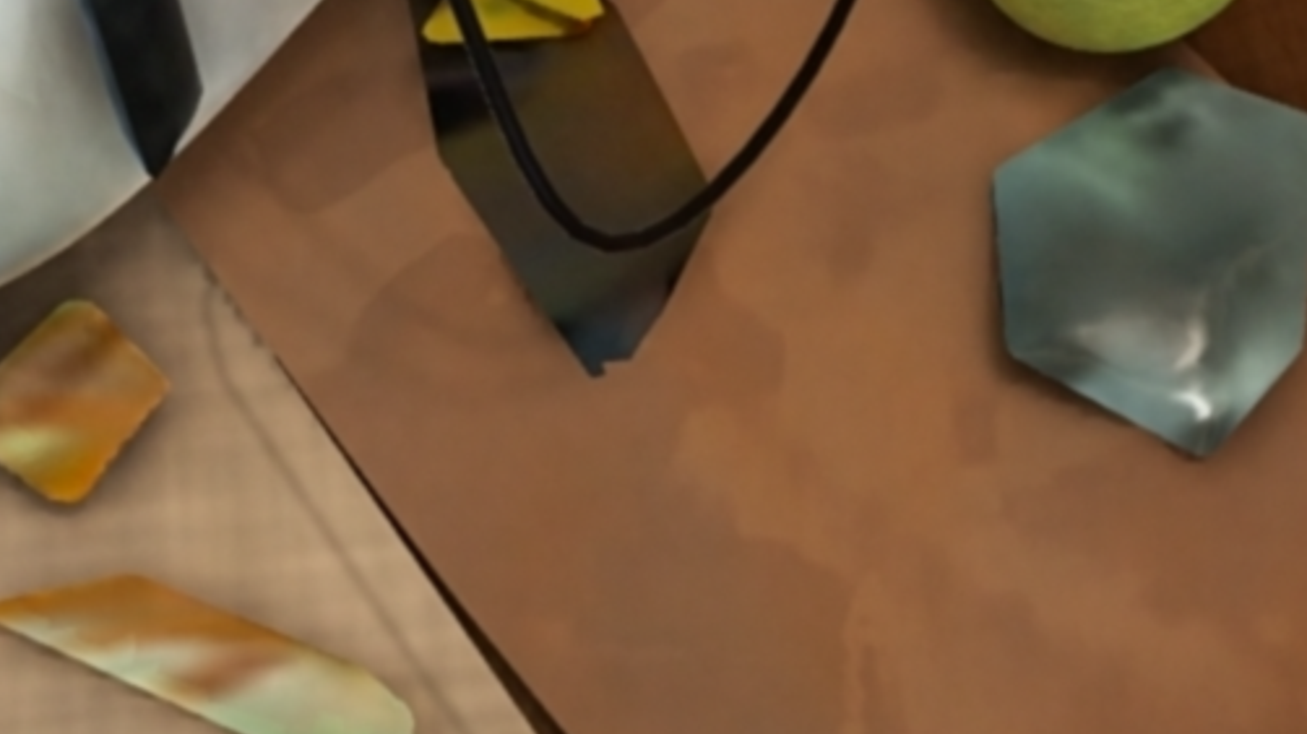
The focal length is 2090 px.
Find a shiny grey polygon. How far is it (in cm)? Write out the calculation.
Pixel: (1201, 245)
Endpoints: (992, 193), (1306, 302)
Size in the image = √((1306 - 992)² + (302 - 193)²) = 332 px
True size ≈ 6.6 cm
Depth = focal length · true size / size in the image = 2090 · 6.6 / 332 = 41.5 cm
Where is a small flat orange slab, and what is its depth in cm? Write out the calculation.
Pixel: (97, 404)
Endpoints: (5, 465), (130, 341)
Size in the image = √((130 - 5)² + (465 - 341)²) = 176 px
True size ≈ 3.4 cm
Depth = focal length · true size / size in the image = 2090 · 3.4 / 176 = 40.4 cm
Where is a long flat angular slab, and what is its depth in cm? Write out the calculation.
Pixel: (311, 691)
Endpoints: (192, 710), (239, 614)
Size in the image = √((239 - 192)² + (710 - 614)²) = 107 px
True size ≈ 2.0 cm
Depth = focal length · true size / size in the image = 2090 · 2.0 / 107 = 39.1 cm
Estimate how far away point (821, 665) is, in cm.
39.2
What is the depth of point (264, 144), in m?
0.446
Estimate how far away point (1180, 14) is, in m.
0.428
